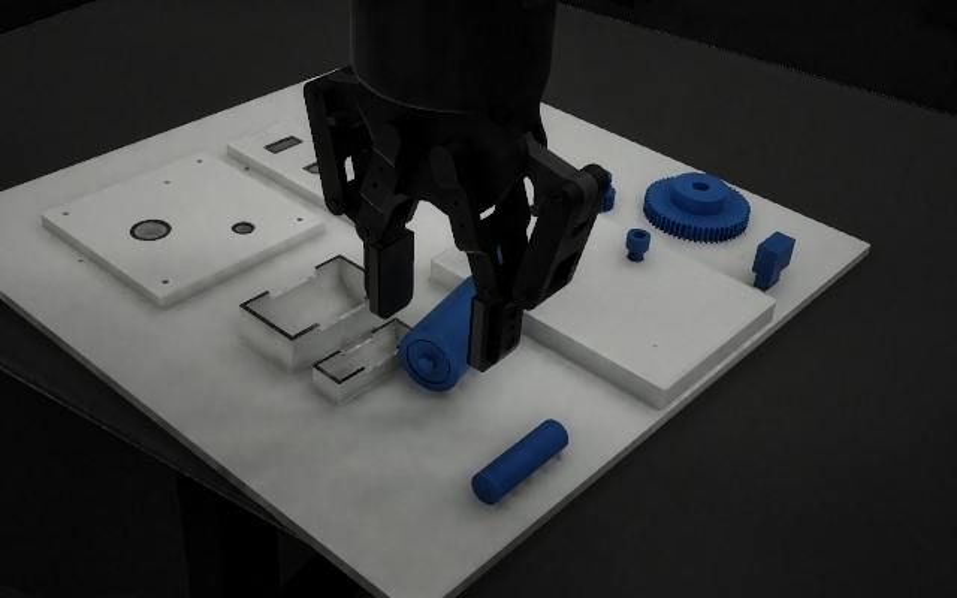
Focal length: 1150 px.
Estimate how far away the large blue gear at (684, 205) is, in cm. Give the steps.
Physical size ~ 6.2 cm
Edge pixels: (644, 198), (748, 216)
Size in pixels = sqrt((748 - 644)**2 + (216 - 198)**2) = 106 px
Depth = focal length * physical size / size in pixels = 1150 * 6.2 / 106 = 67.3 cm
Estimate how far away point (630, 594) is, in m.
0.457
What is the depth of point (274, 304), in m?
0.568
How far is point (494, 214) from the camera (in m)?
0.459
